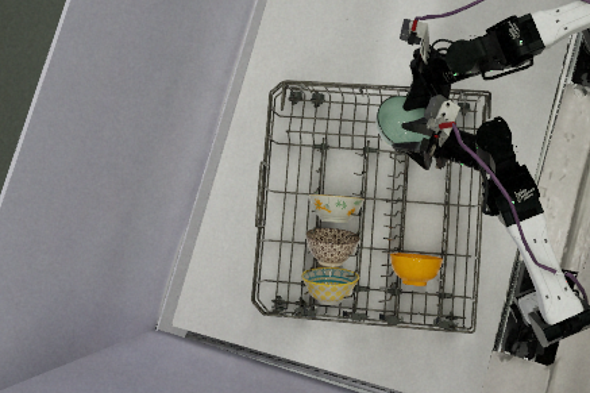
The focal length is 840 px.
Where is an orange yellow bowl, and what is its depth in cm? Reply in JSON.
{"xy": [409, 272], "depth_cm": 174.2}
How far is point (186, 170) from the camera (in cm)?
181.1
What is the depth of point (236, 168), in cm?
193.4
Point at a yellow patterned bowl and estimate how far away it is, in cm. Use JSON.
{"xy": [324, 291], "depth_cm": 174.5}
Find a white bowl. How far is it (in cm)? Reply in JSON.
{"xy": [344, 207], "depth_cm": 177.1}
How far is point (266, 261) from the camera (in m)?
1.90
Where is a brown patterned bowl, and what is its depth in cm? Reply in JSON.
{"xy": [319, 243], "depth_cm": 175.4}
